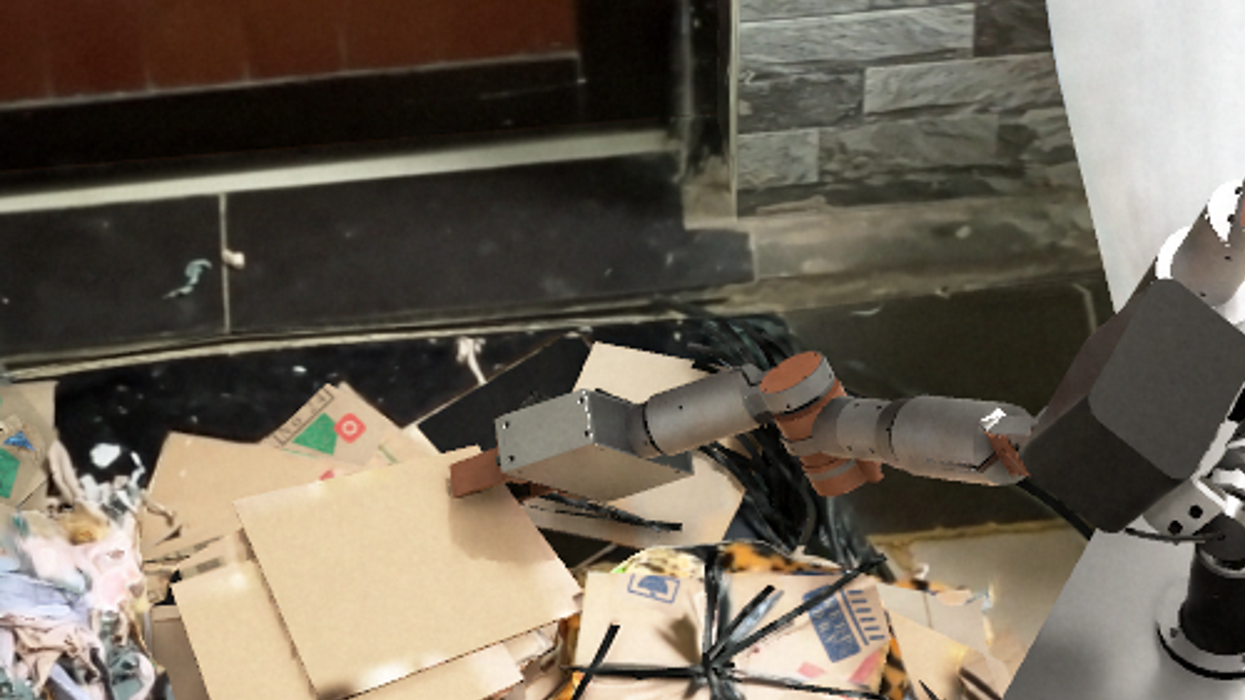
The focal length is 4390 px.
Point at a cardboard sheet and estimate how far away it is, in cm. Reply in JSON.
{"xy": [436, 579], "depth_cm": 333.0}
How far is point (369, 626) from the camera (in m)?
3.297
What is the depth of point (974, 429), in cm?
307.6
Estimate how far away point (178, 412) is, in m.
3.538
